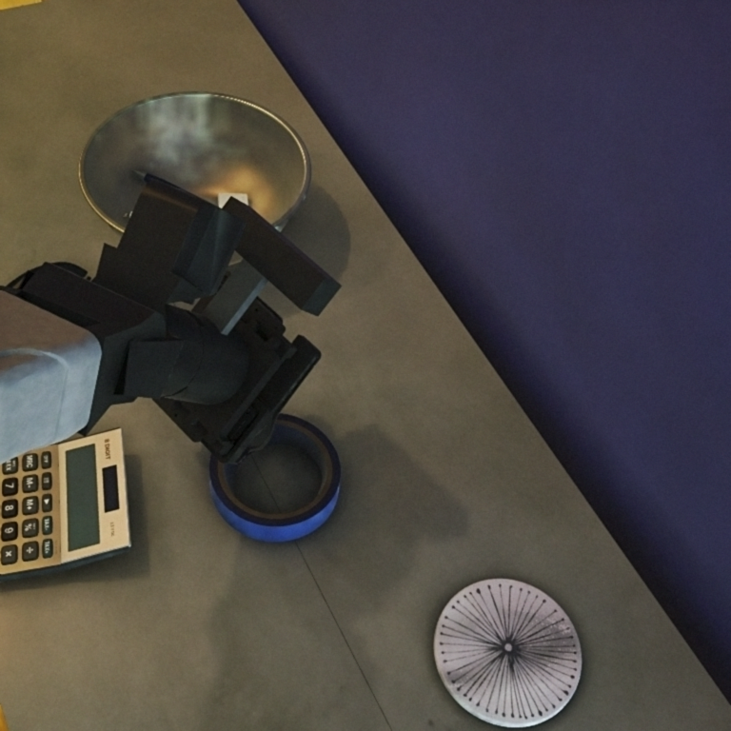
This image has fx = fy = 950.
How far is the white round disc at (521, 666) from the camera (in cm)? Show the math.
Physical size: about 10.3 cm
Endpoints: (452, 597), (562, 707)
Size in pixels = sqrt((562 - 452)^2 + (707 - 597)^2) = 156 px
Depth = focal length * physical size / size in pixels = 950 * 10.3 / 156 = 62.7 cm
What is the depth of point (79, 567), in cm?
67.6
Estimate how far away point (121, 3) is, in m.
1.064
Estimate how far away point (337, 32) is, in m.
0.904
